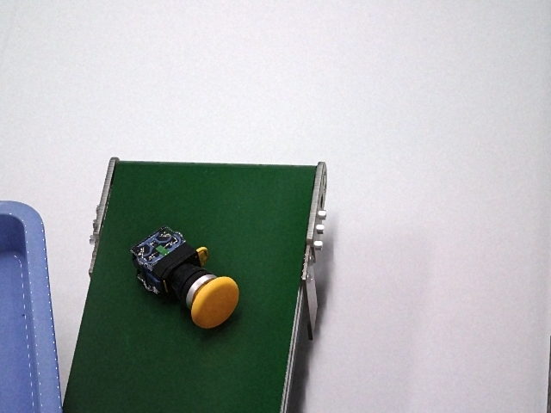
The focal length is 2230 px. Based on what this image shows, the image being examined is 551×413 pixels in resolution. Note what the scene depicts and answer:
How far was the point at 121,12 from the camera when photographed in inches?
70.71

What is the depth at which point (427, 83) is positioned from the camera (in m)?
1.711

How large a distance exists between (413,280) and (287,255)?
0.370ft

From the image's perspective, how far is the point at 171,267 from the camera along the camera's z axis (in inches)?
58.19

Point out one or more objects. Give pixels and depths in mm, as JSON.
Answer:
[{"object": "conveyor belt", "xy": [305, 293], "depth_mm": 1515}, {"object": "yellow push button switch", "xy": [178, 268], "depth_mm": 1481}]

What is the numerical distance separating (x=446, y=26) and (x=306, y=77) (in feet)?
0.392

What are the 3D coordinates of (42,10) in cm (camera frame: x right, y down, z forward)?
(-18.9, -15.9, 180.6)

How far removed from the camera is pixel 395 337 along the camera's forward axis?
1.549m

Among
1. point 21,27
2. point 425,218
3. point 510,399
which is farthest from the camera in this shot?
point 21,27

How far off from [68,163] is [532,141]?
1.147 ft

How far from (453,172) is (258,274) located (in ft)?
0.692

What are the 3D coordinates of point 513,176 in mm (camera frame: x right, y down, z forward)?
(175, -22, 1639)

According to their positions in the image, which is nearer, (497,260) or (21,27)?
(497,260)

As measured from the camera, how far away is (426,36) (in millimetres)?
1745

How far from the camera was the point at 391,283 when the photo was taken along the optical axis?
1.582 meters

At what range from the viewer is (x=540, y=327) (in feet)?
5.061

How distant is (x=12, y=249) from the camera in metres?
1.473

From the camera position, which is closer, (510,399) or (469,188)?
(510,399)
